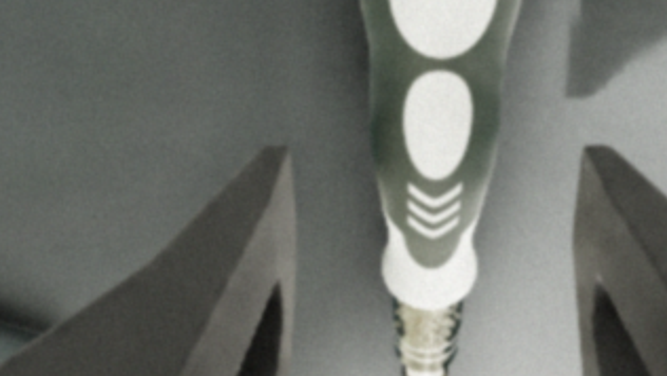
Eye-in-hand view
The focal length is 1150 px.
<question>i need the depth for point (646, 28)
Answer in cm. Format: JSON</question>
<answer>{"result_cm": 12.4}</answer>
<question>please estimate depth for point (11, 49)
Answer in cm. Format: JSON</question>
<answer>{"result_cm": 13.1}</answer>
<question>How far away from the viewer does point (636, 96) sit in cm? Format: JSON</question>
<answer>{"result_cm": 13.3}</answer>
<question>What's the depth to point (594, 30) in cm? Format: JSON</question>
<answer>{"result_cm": 12.5}</answer>
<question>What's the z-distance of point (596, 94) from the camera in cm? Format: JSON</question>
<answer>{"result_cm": 13.3}</answer>
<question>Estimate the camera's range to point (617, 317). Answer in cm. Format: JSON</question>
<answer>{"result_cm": 11.4}</answer>
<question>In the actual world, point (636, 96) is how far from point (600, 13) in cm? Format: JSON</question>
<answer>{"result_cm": 1.4}</answer>
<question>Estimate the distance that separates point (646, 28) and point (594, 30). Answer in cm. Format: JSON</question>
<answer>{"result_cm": 0.6}</answer>
